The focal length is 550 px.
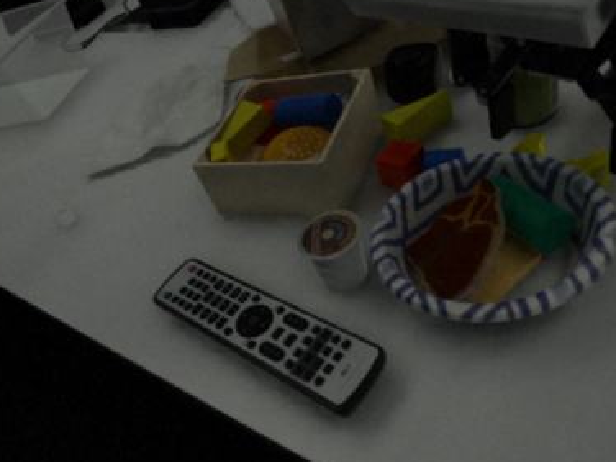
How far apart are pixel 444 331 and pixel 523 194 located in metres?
0.11

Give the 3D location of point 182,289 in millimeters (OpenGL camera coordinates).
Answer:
(-103, -48, -446)

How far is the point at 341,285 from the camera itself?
0.41 meters

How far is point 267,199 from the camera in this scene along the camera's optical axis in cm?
49.4

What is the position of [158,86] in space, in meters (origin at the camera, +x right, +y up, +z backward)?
(-0.211, 0.203, -0.775)

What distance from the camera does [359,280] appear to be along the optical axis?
419mm

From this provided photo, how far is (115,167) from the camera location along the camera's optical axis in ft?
2.21

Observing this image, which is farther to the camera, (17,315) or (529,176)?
(17,315)

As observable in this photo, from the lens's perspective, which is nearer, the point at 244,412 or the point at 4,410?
the point at 244,412

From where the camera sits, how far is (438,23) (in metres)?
0.28

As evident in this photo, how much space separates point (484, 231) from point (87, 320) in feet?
1.14

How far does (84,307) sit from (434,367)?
0.33 m

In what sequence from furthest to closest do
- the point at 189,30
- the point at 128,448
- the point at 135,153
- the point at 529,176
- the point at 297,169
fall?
1. the point at 128,448
2. the point at 189,30
3. the point at 135,153
4. the point at 297,169
5. the point at 529,176

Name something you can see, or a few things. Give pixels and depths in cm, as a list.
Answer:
- white crumpled sheet [200, 107]: 70.1 cm
- clear plastic container [4, 66]: 77.9 cm

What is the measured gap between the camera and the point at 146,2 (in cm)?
93.3

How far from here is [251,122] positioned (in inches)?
20.43

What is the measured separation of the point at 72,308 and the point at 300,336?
25.7 centimetres

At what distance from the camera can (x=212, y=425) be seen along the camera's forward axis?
1.25m
